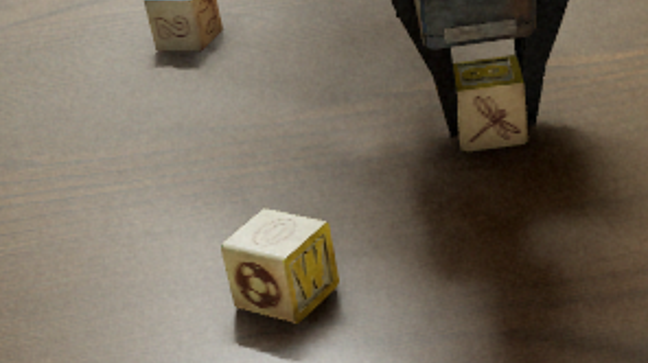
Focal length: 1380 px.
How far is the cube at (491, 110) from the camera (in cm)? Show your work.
Physical size ≈ 4.2 cm
Edges: (487, 59), (494, 148)
Apparent size = √((494 - 487)² + (148 - 59)²) = 89 px
Distance from the camera = focal length × physical size / apparent size = 1380 × 4.2 / 89 = 65.1 cm
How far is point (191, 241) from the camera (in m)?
0.589
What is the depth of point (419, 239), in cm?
56.3
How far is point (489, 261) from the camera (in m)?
0.542
